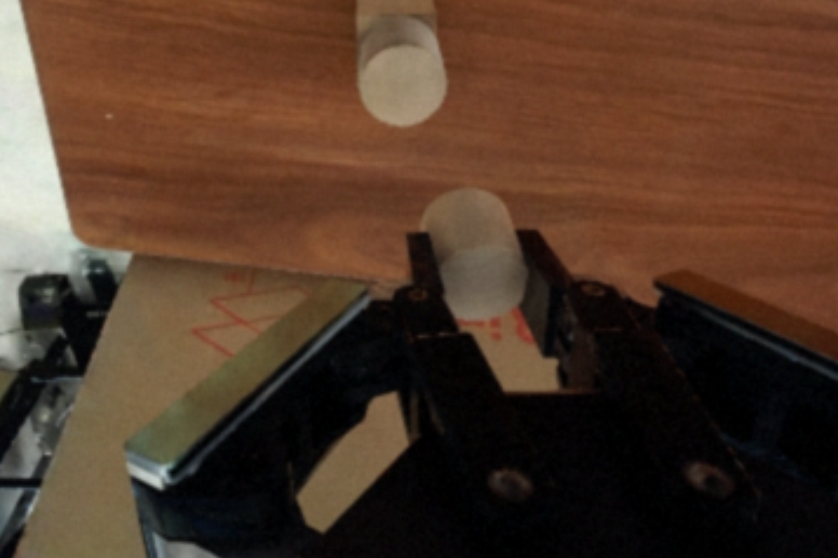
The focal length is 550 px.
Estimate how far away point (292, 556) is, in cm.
7.6
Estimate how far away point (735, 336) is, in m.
0.107
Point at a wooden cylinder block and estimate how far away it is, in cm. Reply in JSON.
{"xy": [475, 275], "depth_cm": 15.2}
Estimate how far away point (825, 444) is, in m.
0.101
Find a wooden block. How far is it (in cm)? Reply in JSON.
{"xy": [376, 10], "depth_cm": 19.9}
